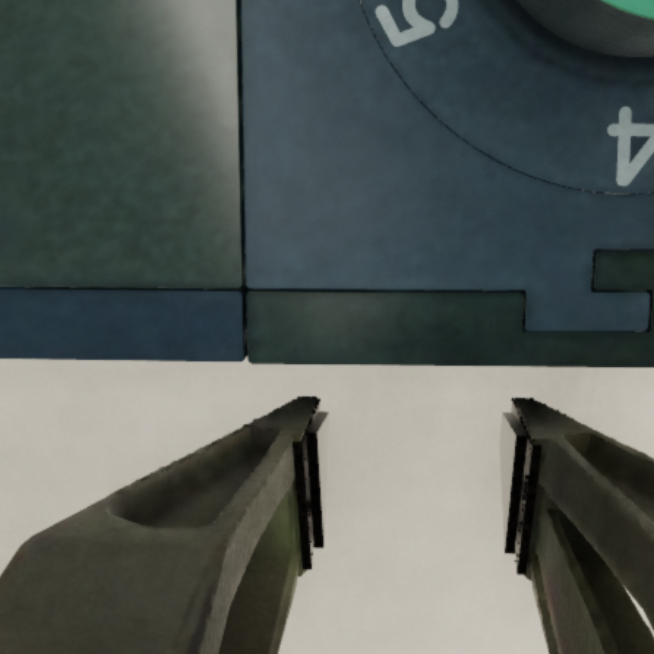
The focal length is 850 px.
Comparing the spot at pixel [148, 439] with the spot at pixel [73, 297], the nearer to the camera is the spot at pixel [73, 297].
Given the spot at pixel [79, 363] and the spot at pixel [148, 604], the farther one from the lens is the spot at pixel [79, 363].
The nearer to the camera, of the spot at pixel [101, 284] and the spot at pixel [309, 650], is the spot at pixel [101, 284].
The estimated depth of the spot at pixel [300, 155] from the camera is 11 cm.
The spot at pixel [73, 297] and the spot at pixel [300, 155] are 4 cm apart.
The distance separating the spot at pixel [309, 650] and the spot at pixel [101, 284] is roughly 13 cm.
